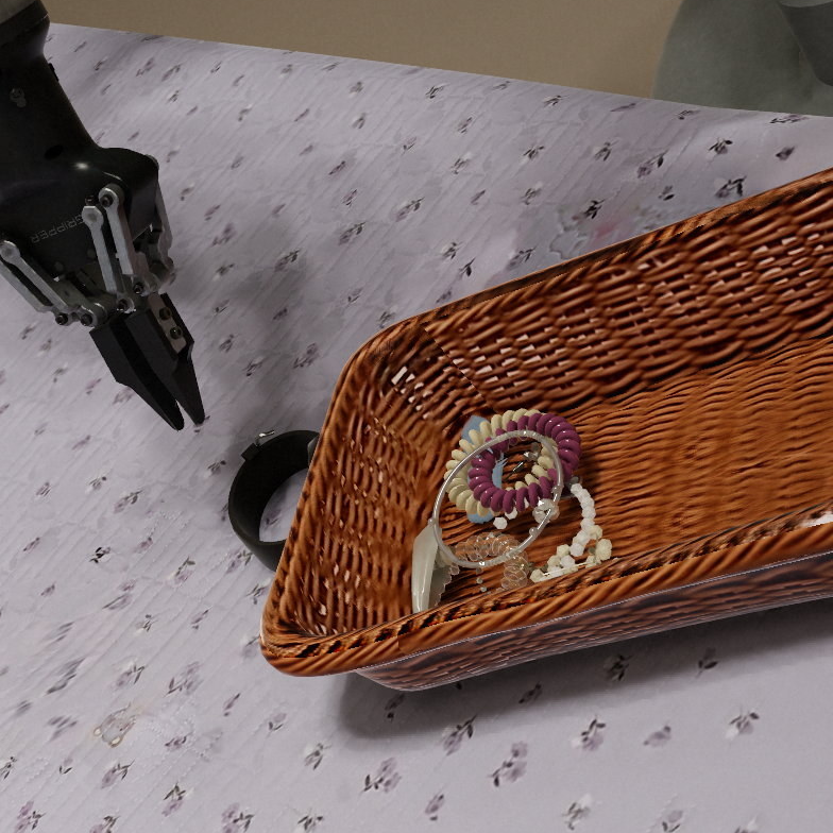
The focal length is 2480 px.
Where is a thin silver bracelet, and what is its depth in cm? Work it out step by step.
Pixel: (550, 515)
Edges: (443, 552), (553, 447)
Size in pixels = √((553 − 443)² + (552 − 447)²) = 152 px
Actual size ≈ 6.3 cm
Distance from the camera = focal length × actual size / size in pixels = 2480 × 6.3 / 152 = 102.8 cm
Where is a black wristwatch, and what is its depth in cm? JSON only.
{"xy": [247, 510], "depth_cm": 116.7}
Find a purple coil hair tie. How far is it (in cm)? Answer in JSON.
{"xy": [506, 500], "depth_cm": 101.5}
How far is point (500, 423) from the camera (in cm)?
107.1
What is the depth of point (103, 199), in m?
1.050
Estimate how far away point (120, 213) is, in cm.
105.7
